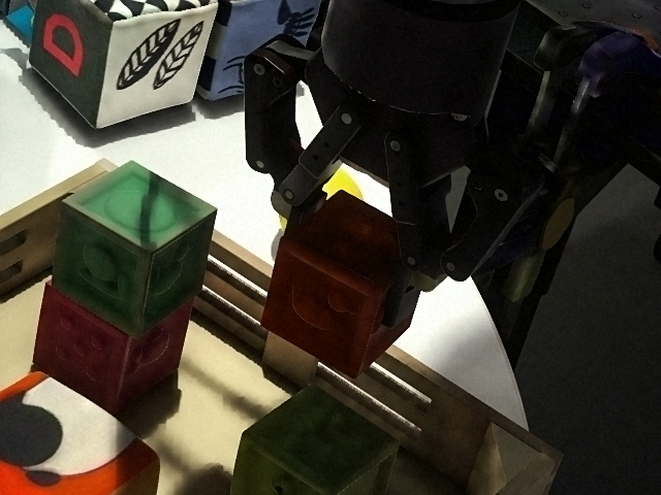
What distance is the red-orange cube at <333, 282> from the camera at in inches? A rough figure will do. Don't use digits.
thirty-two inches
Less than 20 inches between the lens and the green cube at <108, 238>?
no
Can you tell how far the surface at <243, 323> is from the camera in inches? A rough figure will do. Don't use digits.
thirty-eight inches
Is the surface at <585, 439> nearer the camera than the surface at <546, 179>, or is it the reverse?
the surface at <546, 179>
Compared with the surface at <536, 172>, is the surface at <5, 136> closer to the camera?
no
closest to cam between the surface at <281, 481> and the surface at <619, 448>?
the surface at <281, 481>
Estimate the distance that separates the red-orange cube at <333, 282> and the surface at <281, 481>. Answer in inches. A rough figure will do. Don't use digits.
four inches
